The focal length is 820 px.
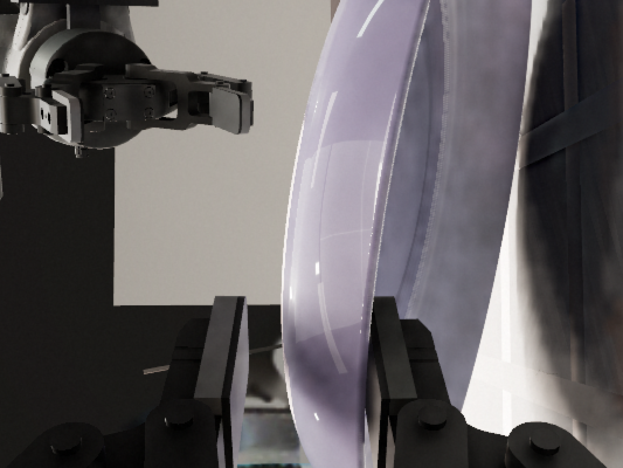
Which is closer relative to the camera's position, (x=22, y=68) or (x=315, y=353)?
(x=315, y=353)

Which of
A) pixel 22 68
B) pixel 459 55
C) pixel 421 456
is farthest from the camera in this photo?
pixel 22 68

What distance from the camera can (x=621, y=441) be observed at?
237 mm

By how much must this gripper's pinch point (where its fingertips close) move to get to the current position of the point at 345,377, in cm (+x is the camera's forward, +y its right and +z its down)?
(-1.8, 0.8, 0.3)

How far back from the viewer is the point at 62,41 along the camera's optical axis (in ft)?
1.677

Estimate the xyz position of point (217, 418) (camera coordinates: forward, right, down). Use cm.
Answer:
(15.1, -1.7, 3.4)

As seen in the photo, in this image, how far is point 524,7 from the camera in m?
0.298

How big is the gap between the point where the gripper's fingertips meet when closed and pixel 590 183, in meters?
0.125

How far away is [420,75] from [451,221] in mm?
81

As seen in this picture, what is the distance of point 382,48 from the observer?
0.159 meters

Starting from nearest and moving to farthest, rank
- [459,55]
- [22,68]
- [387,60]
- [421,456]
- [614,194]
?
[421,456]
[387,60]
[614,194]
[459,55]
[22,68]

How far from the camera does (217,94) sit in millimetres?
469

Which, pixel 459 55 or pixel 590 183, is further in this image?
pixel 459 55

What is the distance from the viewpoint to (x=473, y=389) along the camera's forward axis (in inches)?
16.08

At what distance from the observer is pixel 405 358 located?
160 millimetres

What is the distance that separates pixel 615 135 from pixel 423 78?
0.212ft

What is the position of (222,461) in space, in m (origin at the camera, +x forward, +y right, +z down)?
(0.154, -0.017, 0.042)

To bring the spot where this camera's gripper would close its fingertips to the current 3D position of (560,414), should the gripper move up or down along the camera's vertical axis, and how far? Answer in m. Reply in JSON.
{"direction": "down", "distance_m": 0.038}

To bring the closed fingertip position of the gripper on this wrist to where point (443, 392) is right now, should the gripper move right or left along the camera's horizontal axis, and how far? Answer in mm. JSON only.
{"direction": "right", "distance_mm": 27}

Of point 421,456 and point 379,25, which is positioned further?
point 379,25

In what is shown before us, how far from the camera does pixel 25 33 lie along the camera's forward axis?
0.538 metres

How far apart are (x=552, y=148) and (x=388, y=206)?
0.245ft

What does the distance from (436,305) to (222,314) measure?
0.543 ft

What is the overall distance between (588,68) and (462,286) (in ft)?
0.343

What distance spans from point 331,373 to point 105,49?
15.71 inches

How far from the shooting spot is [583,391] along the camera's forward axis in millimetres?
265

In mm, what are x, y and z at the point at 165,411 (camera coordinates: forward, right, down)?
(145, -26, 31)
